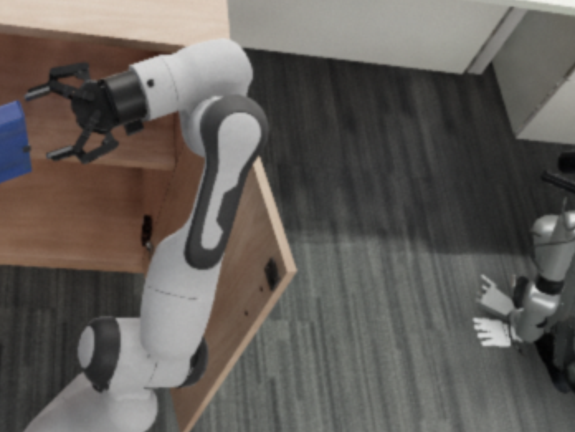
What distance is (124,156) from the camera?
1.848 meters

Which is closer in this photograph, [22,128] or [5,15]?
[22,128]

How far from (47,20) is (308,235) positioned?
119.4 cm

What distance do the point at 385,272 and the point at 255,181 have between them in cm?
111.3

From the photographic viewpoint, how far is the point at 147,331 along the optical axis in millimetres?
1335

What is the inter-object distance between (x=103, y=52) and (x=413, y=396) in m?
1.172

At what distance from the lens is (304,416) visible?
2194mm

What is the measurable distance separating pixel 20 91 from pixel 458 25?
1483 mm

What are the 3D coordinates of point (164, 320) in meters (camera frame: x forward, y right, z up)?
(1.320, -0.187, -0.156)

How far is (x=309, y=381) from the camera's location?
7.370ft

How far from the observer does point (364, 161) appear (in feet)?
8.796

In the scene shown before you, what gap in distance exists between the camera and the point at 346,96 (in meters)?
2.800

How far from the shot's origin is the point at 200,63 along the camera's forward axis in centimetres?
129.3

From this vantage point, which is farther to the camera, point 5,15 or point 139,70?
point 5,15

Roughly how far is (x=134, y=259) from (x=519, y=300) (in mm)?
978

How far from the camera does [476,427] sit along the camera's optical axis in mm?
2325

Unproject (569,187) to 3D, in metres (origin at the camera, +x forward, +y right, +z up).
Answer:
(2.124, 0.659, 0.069)

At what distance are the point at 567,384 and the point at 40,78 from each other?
5.112ft

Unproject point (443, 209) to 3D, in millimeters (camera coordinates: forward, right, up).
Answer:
(2675, 464, 22)

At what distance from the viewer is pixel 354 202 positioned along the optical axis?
8.486ft
